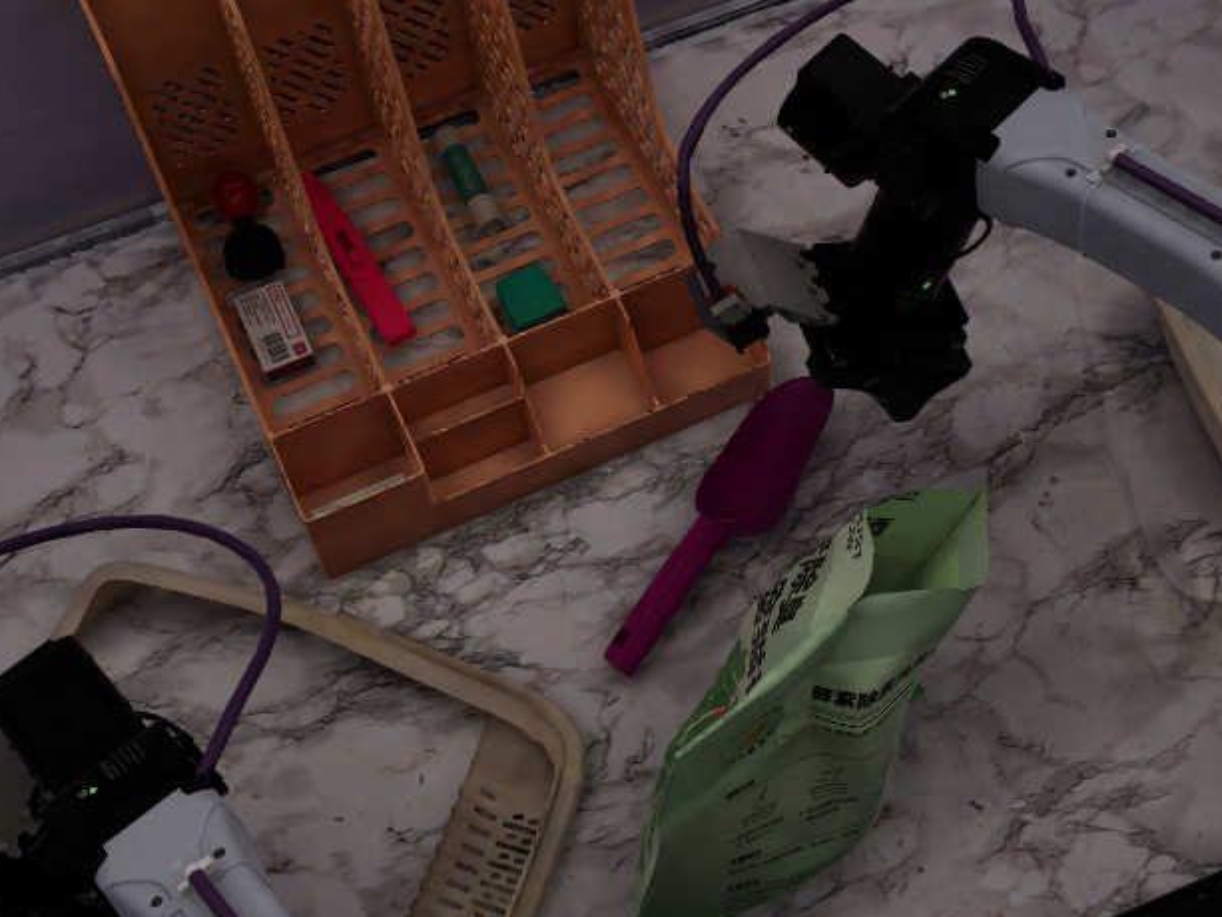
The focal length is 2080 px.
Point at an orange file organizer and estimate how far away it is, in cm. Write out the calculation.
Pixel: (551, 431)
Edge pixels: (195, 272), (649, 78)
Apparent size = sqrt((649 - 195)^2 + (272 - 78)^2) = 494 px
True size: about 35.2 cm
Distance = focal length * true size / apparent size = 2080 * 35.2 / 494 = 148.2 cm
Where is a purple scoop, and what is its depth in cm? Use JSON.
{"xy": [758, 489], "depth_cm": 138.2}
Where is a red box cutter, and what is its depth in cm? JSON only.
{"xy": [389, 311], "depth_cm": 144.3}
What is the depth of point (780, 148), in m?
1.515
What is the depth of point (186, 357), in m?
1.451
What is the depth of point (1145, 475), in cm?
138.6
